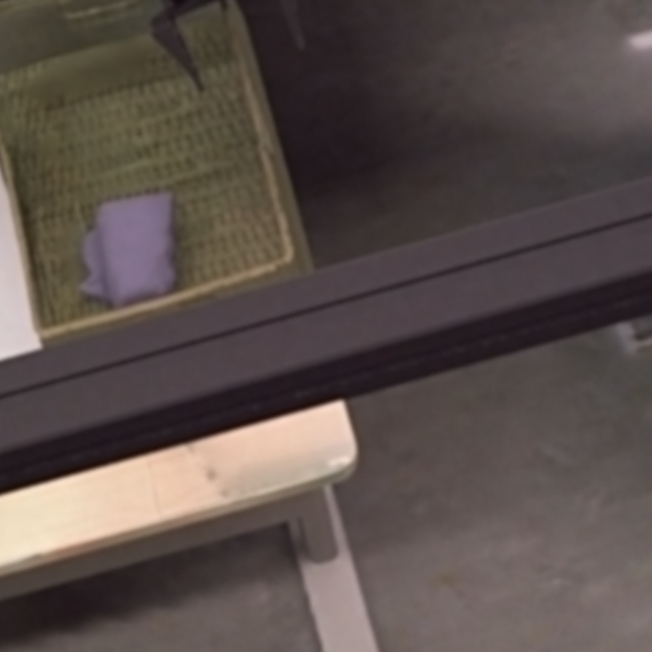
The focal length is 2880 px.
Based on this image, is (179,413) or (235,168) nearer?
(179,413)

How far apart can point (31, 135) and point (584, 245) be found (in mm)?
1836

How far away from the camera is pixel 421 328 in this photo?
1.12 meters

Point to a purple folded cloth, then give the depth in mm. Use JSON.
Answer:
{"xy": [125, 238], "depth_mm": 2780}

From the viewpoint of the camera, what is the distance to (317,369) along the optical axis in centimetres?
111.9

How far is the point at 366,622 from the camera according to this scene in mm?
3260

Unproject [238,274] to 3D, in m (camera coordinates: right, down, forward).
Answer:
(-0.081, -0.048, 2.682)

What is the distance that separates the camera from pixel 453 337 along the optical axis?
1.12 metres

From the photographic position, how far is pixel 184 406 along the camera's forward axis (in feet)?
3.66

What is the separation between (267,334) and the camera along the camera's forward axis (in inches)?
44.27

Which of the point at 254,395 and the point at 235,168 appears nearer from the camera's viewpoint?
the point at 254,395

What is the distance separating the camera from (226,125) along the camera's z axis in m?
2.90

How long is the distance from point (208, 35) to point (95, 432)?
1.86m

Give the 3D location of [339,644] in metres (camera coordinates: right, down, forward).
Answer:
(0.015, 0.360, 3.249)

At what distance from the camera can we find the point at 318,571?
3.29 metres

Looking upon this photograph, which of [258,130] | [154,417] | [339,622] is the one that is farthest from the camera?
[339,622]

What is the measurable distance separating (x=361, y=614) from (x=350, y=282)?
2163mm

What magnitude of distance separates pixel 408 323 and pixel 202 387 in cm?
8.4
